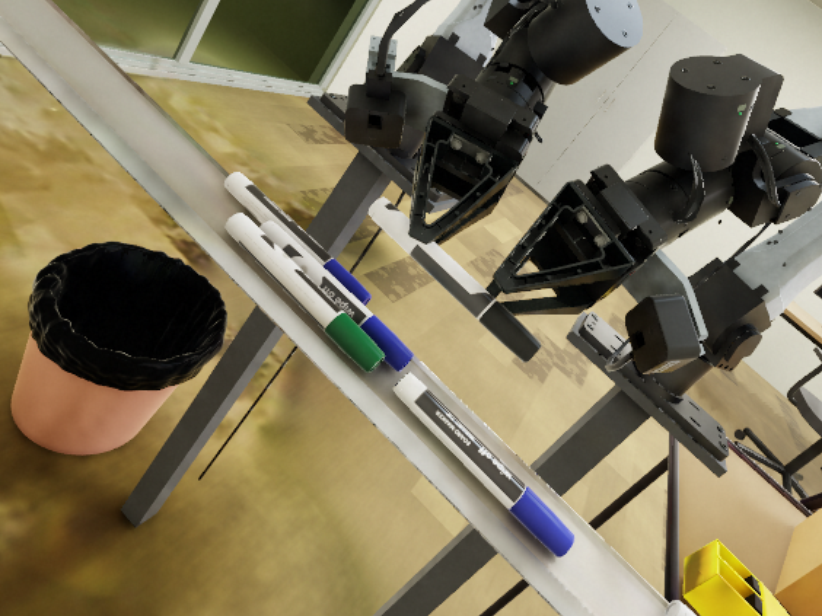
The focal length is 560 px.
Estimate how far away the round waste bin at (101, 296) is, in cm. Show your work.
Physical span ≈ 37.3 cm
Edge pixels: (104, 451), (139, 246)
Apparent span = √((139 − 104)² + (451 − 246)²) = 208 px
Distance from the camera = focal length × physical span ÷ apparent span = 560 × 37.3 ÷ 208 = 100.4 cm
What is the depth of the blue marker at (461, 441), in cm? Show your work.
Physical span ≈ 10.0 cm
Edge pixels: (400, 380), (519, 499)
Apparent span = √((519 − 400)² + (499 − 380)²) = 168 px
Distance from the camera = focal length × physical span ÷ apparent span = 560 × 10.0 ÷ 168 = 33.3 cm
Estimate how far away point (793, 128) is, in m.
0.445
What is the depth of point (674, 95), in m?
0.364
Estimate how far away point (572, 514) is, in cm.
37.1
